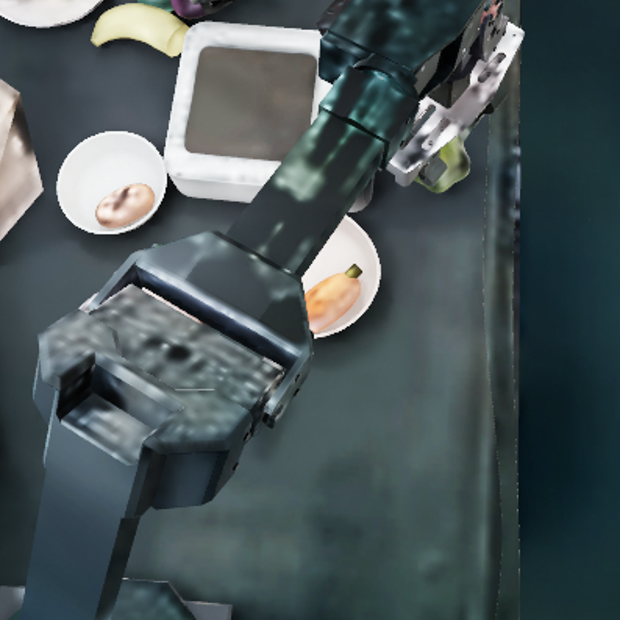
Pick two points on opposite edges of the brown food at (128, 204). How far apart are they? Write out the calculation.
Real size ≈ 5.5 cm
Endpoints: (97, 220), (153, 192)
Apparent size = √((153 - 97)² + (220 - 192)²) = 63 px
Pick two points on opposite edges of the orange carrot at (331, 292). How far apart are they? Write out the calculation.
Real size ≈ 3.5 cm
Endpoints: (322, 279), (345, 313)
Apparent size = √((345 - 322)² + (313 - 279)²) = 41 px
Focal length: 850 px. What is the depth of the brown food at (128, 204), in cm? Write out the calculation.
Depth = focal length × real size / apparent size = 850 × 5.5 / 63 = 74.2 cm
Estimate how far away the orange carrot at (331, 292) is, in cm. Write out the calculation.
Depth = focal length × real size / apparent size = 850 × 3.5 / 41 = 72.6 cm
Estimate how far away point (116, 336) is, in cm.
37.8
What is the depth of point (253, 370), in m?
0.40
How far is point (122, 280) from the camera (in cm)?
41.3
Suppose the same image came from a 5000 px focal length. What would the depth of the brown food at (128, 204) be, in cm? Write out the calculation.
Depth = focal length × real size / apparent size = 5000 × 5.5 / 63 = 436.5 cm
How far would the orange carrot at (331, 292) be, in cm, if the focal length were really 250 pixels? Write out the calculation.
Depth = focal length × real size / apparent size = 250 × 3.5 / 41 = 21.3 cm
